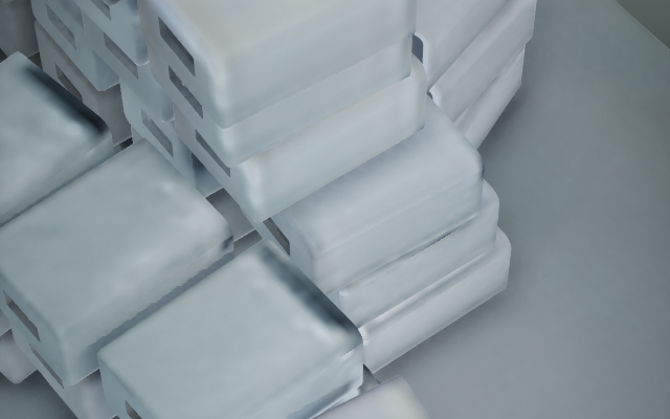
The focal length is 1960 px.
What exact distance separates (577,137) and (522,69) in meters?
0.03

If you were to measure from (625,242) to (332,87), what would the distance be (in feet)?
0.43

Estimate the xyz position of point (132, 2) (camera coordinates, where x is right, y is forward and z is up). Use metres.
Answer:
(-0.042, 0.410, 0.043)

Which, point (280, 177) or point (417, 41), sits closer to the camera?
point (280, 177)

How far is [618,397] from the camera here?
483 mm

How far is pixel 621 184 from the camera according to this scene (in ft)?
1.71

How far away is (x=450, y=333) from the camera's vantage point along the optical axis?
1.622 feet

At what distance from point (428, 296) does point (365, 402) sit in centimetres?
7.6

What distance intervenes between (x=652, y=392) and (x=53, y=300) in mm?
155

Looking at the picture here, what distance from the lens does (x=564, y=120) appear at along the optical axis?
1.755ft

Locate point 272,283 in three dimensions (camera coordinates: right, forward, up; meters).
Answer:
(-0.013, 0.421, -0.016)

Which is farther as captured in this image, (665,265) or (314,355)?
(665,265)

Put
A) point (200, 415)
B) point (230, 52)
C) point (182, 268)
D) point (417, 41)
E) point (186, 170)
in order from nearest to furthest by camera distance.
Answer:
point (230, 52) < point (200, 415) < point (182, 268) < point (186, 170) < point (417, 41)

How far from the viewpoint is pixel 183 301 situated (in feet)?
1.37

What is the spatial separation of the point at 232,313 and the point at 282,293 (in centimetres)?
1.1

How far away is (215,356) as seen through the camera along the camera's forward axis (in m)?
0.41

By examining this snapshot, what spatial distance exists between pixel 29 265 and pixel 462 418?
118mm

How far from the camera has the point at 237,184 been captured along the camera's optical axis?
1.397 feet

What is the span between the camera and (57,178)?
1.454ft

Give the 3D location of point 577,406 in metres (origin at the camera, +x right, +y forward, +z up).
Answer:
(0.059, 0.482, -0.048)

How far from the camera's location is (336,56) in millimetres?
389

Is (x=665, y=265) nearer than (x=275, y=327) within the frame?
No

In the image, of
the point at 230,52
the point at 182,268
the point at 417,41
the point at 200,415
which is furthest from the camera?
the point at 417,41
